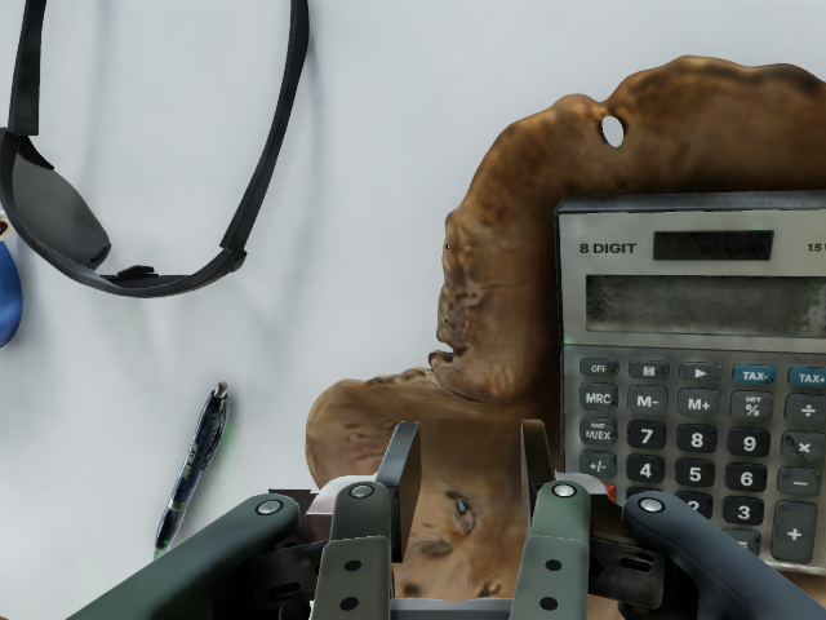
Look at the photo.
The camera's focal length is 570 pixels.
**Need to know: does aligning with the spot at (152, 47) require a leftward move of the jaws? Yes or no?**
yes

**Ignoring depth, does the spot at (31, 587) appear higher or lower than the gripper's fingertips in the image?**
lower

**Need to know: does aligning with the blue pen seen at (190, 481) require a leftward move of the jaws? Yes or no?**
yes

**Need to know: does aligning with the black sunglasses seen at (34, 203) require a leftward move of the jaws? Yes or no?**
yes

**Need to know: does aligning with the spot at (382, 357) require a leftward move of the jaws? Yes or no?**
yes

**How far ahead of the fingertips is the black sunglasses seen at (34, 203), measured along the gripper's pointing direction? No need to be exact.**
13 centimeters

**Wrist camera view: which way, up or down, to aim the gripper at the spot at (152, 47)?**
up

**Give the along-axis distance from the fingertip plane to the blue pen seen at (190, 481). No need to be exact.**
13 centimeters

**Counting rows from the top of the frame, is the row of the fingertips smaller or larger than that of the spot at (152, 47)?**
larger

